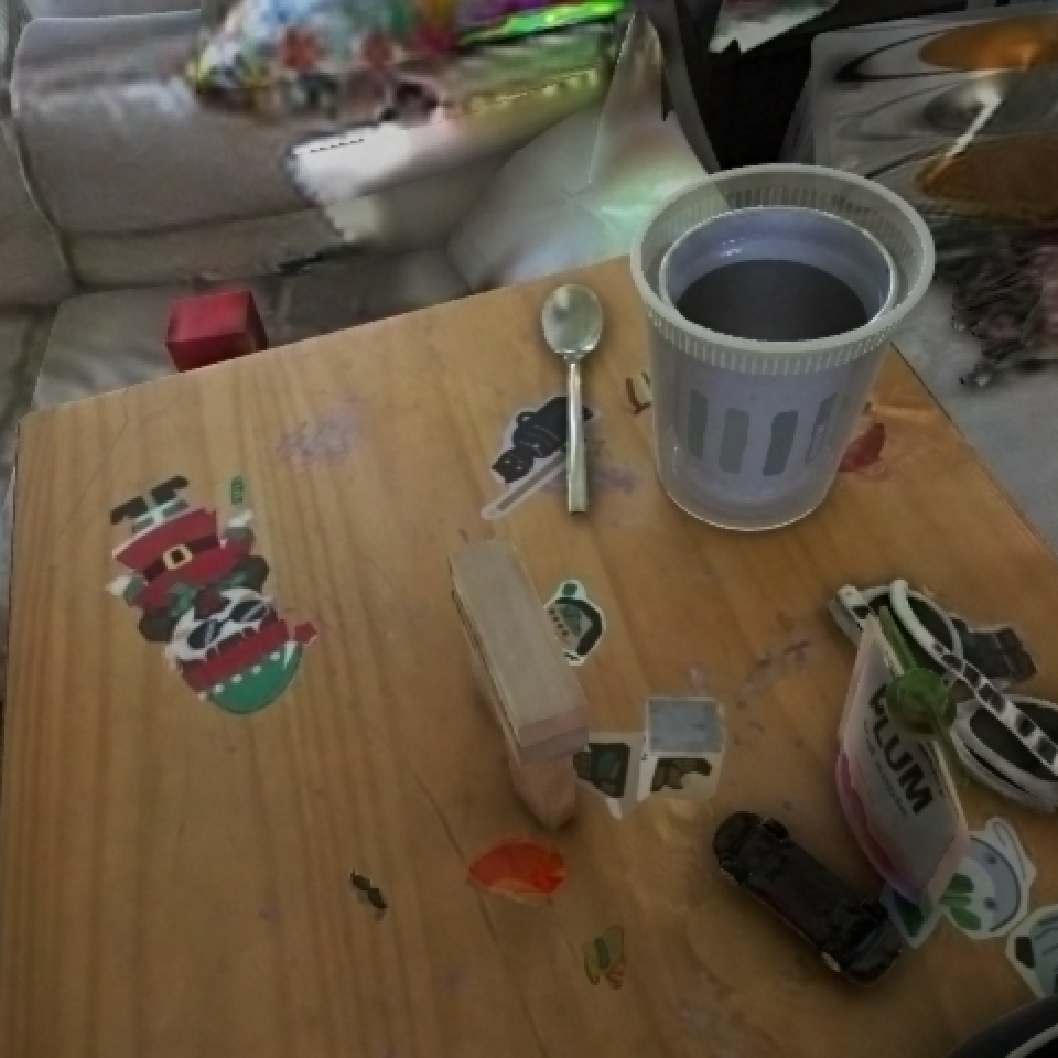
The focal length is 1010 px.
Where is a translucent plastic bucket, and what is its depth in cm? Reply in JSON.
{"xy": [717, 452], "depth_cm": 45.5}
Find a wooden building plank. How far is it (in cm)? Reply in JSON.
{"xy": [514, 646], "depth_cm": 34.5}
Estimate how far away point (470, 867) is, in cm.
42.4
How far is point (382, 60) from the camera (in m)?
1.469
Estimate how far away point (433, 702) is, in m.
0.473
